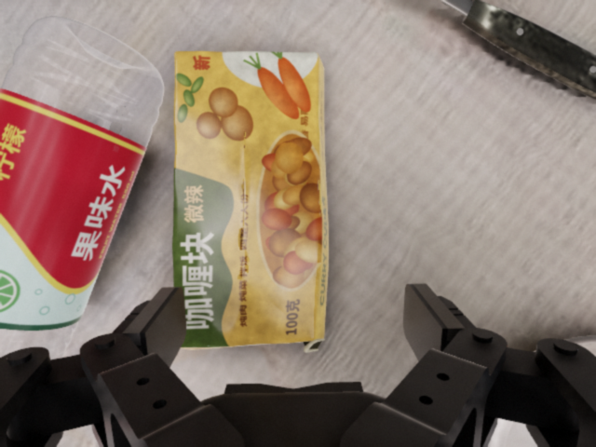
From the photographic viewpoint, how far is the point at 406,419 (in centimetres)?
6.4

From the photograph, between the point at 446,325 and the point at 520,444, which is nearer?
the point at 446,325

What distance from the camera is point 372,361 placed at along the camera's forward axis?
8.20 inches

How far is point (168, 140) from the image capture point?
0.692 ft

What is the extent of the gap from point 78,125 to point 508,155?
0.213 metres

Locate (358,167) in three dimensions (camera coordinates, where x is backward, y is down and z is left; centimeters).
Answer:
(-21.1, -3.1, -3.3)

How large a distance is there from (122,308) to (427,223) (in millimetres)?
175

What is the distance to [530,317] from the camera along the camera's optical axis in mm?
208

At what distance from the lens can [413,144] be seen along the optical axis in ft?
0.690

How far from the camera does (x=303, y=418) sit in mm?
75

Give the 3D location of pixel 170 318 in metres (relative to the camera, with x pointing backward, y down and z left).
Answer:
(-0.131, 0.033, 0.044)

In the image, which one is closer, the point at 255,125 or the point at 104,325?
the point at 255,125

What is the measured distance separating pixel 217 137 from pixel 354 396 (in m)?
0.144

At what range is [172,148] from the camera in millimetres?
211

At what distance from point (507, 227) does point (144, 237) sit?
0.659ft

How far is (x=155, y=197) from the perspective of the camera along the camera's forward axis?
0.211m

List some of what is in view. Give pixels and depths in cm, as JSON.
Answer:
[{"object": "steel ladle", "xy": [565, 67], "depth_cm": 19.6}]

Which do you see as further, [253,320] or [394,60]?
[394,60]
